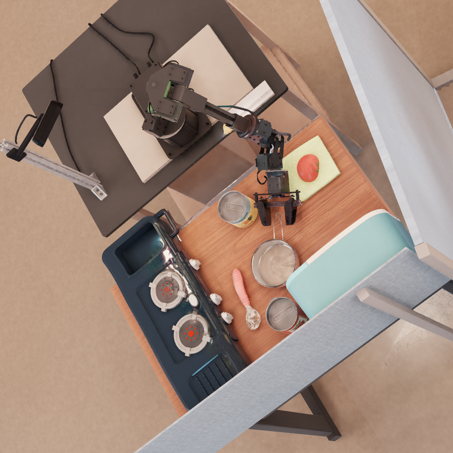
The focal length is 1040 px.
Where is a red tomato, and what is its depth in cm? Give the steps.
Position in the image: (306, 165)
Opposite edges: (308, 154), (308, 182)
Apparent span = 182 − 154 = 28 px
Actual span ≈ 5.5 cm
Depth = focal length × actual span / apparent span = 1040 × 5.5 / 28 = 204.3 cm
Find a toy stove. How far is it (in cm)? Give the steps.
Position in the image: (156, 293)
Opposite edges: (140, 328), (209, 289)
Apparent span = √((209 − 140)² + (328 − 289)²) = 79 px
Actual span ≈ 16.9 cm
Depth = focal length × actual span / apparent span = 1040 × 16.9 / 79 = 222.5 cm
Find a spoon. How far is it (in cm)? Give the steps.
Position in the image: (242, 295)
Opposite edges: (236, 268), (256, 328)
Apparent span = √((256 − 236)² + (328 − 268)²) = 63 px
Actual span ≈ 13.1 cm
Depth = focal length × actual span / apparent span = 1040 × 13.1 / 63 = 216.3 cm
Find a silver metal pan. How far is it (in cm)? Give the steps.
Position in the image: (270, 268)
Opposite edges: (261, 243), (299, 264)
Apparent span = √((299 − 261)² + (264 − 243)²) = 43 px
Actual span ≈ 8.9 cm
Depth = focal length × actual span / apparent span = 1040 × 8.9 / 43 = 215.3 cm
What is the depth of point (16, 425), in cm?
320.5
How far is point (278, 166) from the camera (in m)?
2.042
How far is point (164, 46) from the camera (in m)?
2.350
